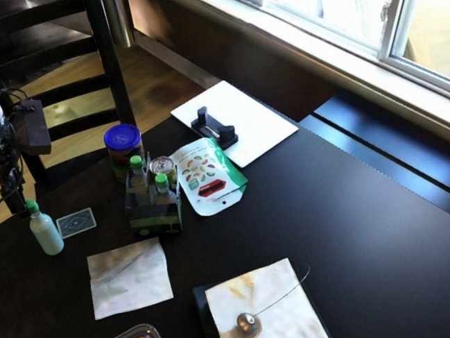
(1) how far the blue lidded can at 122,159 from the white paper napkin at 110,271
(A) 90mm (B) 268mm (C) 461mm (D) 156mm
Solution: B
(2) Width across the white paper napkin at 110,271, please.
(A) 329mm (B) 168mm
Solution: B
